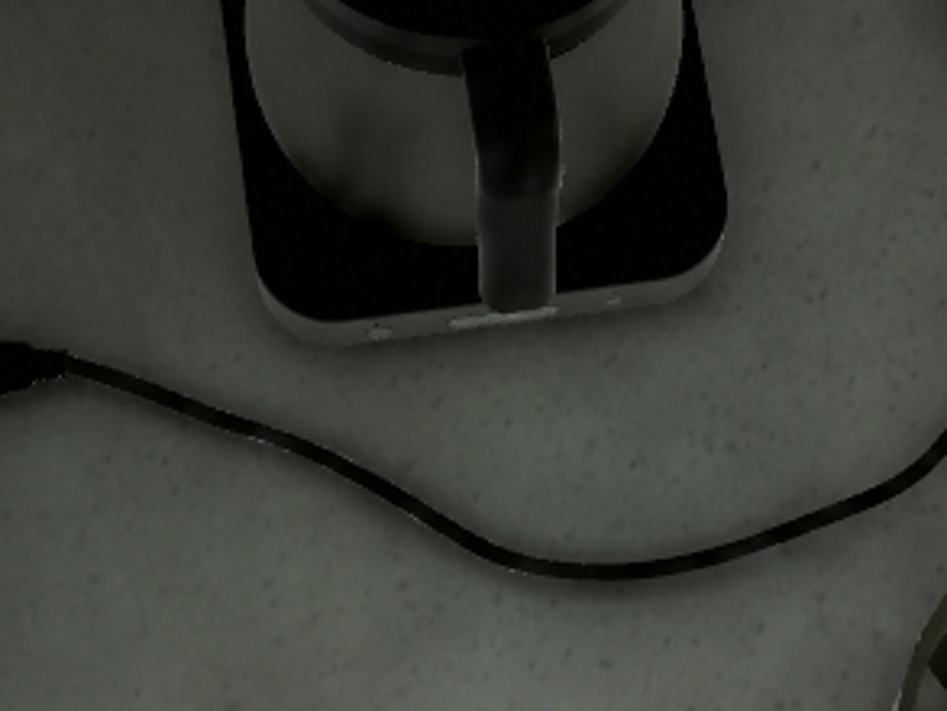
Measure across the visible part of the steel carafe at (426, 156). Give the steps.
Physical size ≈ 12.3 cm
Edge pixels: (288, 156), (639, 156)
Size in the image = 639 − 288 = 351 px
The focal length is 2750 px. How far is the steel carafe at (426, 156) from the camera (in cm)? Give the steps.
Distance from the camera = focal length × physical size / size in the image = 2750 × 12.3 / 351 = 96.4 cm
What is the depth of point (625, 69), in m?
0.908
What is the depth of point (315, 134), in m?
0.936
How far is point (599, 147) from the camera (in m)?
0.939
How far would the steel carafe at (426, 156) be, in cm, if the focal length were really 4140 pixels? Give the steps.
Distance from the camera = focal length × physical size / size in the image = 4140 × 12.3 / 351 = 145.1 cm
